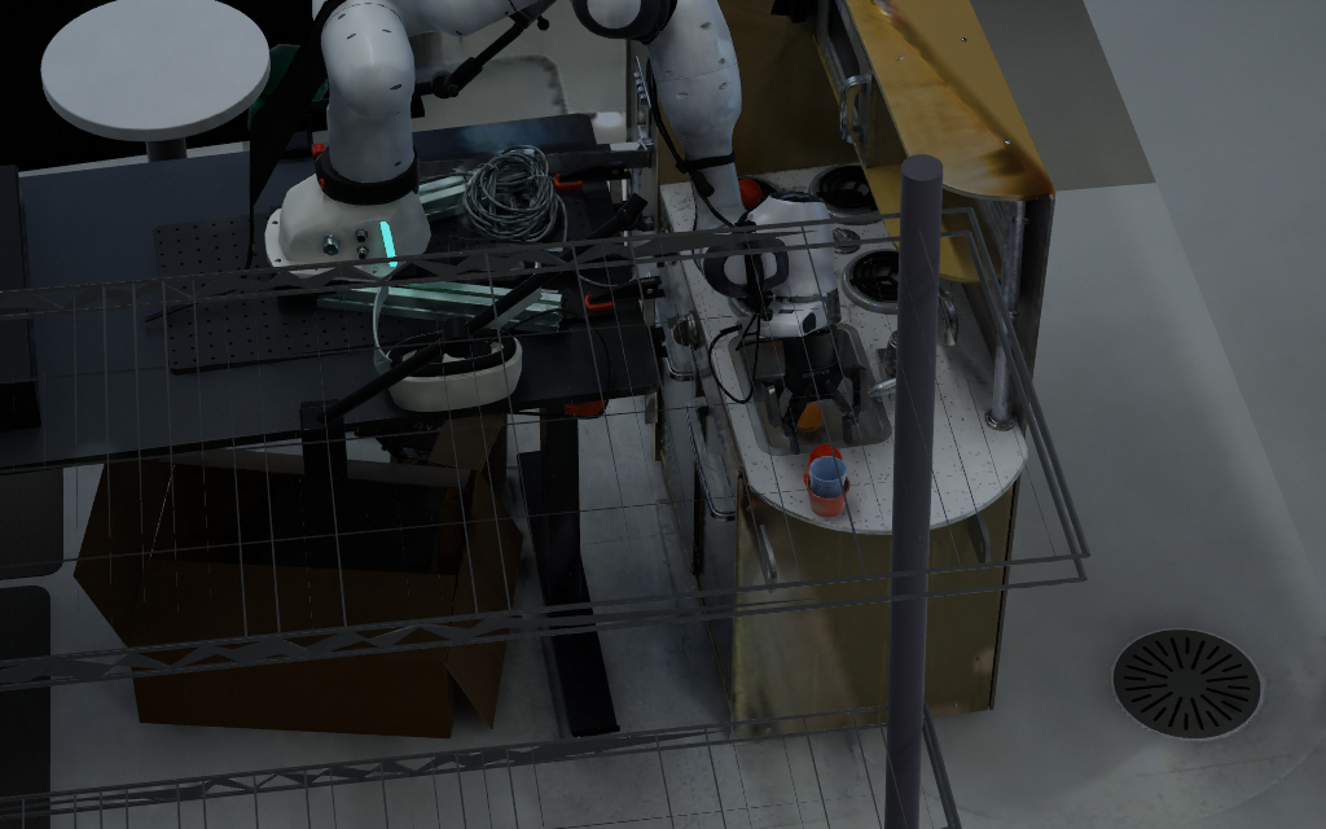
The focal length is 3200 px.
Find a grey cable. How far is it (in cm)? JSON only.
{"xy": [528, 166], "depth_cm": 445.2}
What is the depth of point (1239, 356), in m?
5.33
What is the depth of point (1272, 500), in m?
5.08
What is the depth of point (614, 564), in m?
4.96
